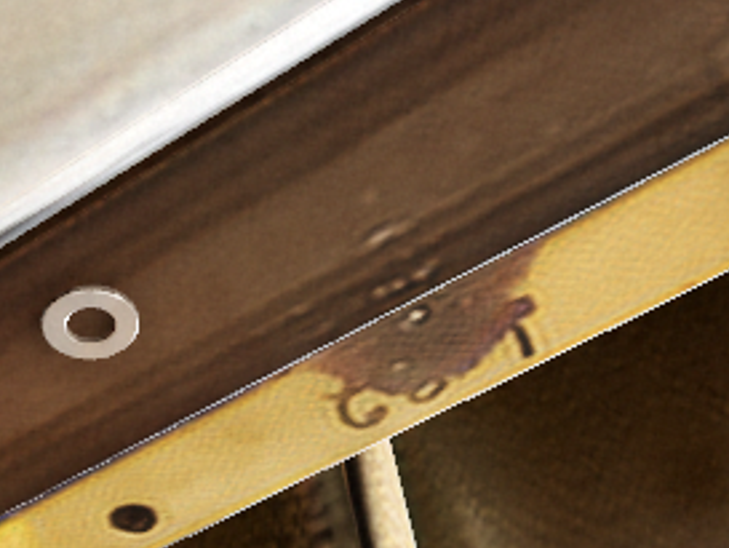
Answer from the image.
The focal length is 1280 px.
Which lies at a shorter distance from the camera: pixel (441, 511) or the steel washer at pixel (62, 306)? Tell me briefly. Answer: The steel washer at pixel (62, 306).
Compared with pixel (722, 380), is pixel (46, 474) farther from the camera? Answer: no
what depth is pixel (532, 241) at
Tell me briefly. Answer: Around 319 mm.
